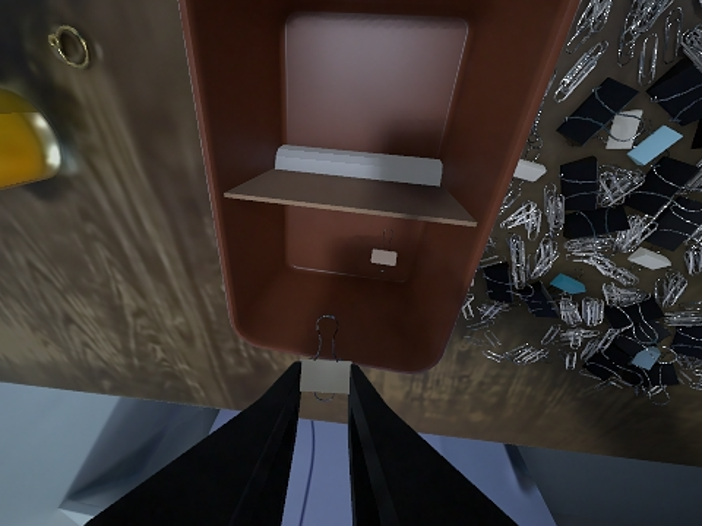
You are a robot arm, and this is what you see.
lateral delta fingertips to the black binder clip at pixel column 693, row 335
(in m) Digits only. Positive means right. Answer: +0.29
pointing at the ring: required horizontal and vertical move
(in m) Digits only. Count right and down as positive. Answer: [-0.19, -0.16]
How far off is the ring from whoever took this picture in m? Digits only. Answer: 0.20
The black binder clip at pixel column 693, row 335: how far in front of the fingers, along the direction the hand points in m? Digits only. Answer: 0.11
